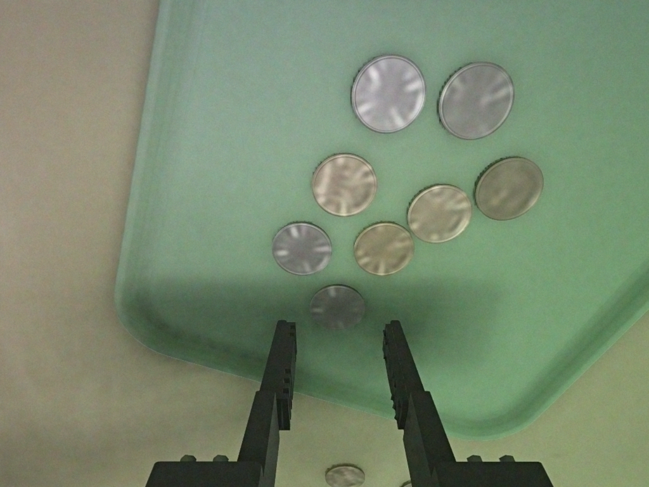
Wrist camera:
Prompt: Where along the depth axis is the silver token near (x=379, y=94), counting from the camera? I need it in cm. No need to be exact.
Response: 12

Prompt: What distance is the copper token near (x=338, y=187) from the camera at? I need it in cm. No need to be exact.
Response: 13

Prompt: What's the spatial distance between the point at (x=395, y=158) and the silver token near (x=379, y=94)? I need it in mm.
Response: 23

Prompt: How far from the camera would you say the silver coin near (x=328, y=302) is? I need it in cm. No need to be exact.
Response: 16

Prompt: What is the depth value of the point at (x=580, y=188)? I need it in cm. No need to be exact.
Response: 13

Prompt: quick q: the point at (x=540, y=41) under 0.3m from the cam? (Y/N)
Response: Y

